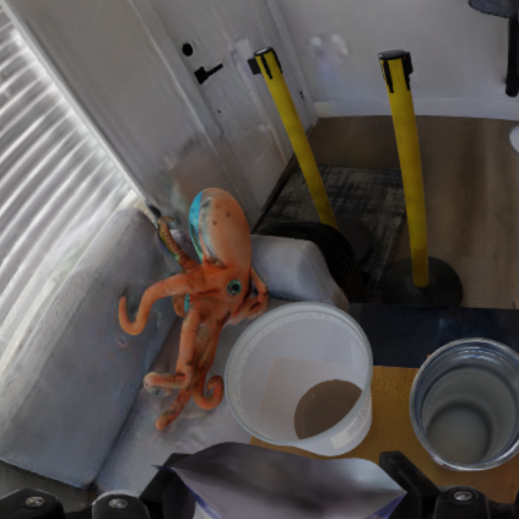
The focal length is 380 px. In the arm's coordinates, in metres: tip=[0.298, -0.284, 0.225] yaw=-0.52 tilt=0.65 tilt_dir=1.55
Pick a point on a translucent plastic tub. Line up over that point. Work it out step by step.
Translucent plastic tub: pixel (298, 383)
Where the gripper would land: (368, 507)
Error right in the image ~ -0.060 m
Error up in the image ~ 0.136 m
Image right, in the arm's axes = (cos(yaw), sin(yaw)) = (cos(-0.52), sin(-0.52)) = (0.868, -0.497)
Image up, in the arm's axes = (-sin(yaw), cos(yaw)) = (0.497, 0.868)
Move = error right * image right + error up * image up = -0.060 * (0.868, -0.497) + 0.136 * (0.497, 0.868) = (0.016, 0.148) m
Target = tip + move = (0.298, -0.284) + (0.016, 0.148) = (0.314, -0.136) m
Length of the move = sqrt(0.016**2 + 0.148**2) = 0.149 m
Lined up to begin with (within 0.02 m)? 0.149 >= 0.02, so no
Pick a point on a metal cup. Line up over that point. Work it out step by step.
Metal cup: pixel (488, 383)
Where the gripper would land: (368, 507)
Error right in the image ~ 0.123 m
Error up in the image ~ 0.084 m
Image right, in the arm's axes = (cos(yaw), sin(yaw)) = (cos(-0.52), sin(-0.52)) = (0.868, -0.497)
Image up, in the arm's axes = (-sin(yaw), cos(yaw)) = (0.497, 0.868)
Move = error right * image right + error up * image up = 0.123 * (0.868, -0.497) + 0.084 * (0.497, 0.868) = (0.149, 0.012) m
Target = tip + move = (0.298, -0.284) + (0.149, 0.012) = (0.447, -0.272) m
Length of the move = sqrt(0.149**2 + 0.012**2) = 0.149 m
Lined up to begin with (within 0.02 m)? 0.149 >= 0.02, so no
